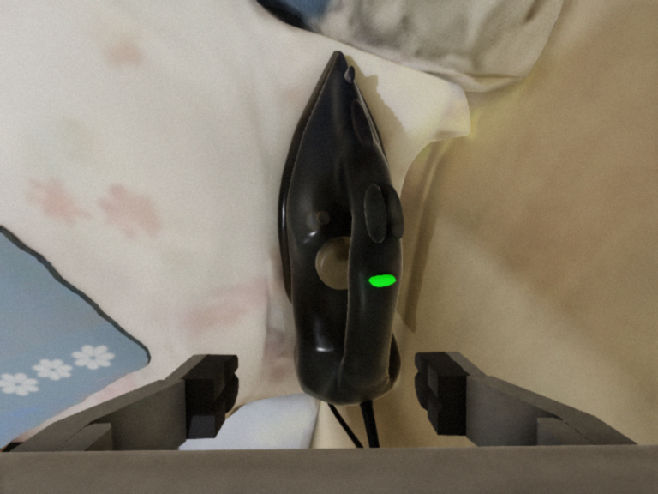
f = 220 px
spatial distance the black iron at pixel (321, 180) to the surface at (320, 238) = 4.3cm
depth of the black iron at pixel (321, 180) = 16.4cm
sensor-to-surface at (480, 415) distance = 6.1cm
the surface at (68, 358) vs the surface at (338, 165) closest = the surface at (338, 165)
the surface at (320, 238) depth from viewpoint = 17.2cm
